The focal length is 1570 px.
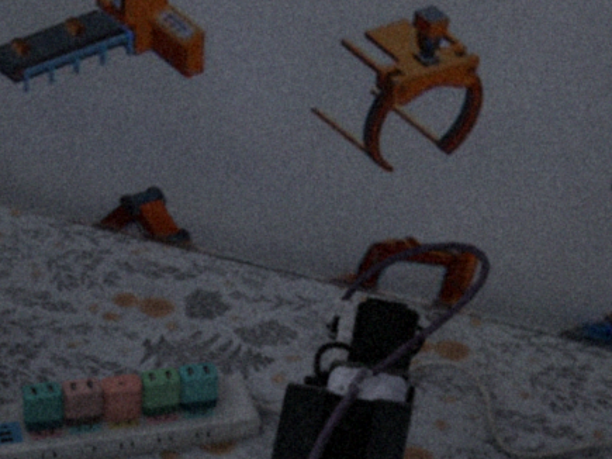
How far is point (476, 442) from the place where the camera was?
1739 mm

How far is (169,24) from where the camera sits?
1.88 metres

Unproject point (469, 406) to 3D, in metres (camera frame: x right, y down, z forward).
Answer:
(0.186, 0.201, 1.791)

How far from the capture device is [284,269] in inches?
79.02

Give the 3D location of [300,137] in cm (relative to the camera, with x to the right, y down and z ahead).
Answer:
(-0.7, -11.1, 191.1)

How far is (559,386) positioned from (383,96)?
39.5 centimetres

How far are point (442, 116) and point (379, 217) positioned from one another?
0.547 ft

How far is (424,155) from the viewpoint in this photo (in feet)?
6.15

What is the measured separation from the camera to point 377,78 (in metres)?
1.84

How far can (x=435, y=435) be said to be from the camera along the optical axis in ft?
5.72

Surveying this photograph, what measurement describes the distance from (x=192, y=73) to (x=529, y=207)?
1.423ft

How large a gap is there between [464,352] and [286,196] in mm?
298

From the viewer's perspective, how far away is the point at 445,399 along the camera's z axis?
1.80 metres

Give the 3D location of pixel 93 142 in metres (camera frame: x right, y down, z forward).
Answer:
(-0.270, -0.110, 2.004)

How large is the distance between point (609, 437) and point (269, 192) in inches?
20.40

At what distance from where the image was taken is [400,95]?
1.84m

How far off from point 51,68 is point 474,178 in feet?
1.78

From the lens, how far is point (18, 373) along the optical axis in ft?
5.84
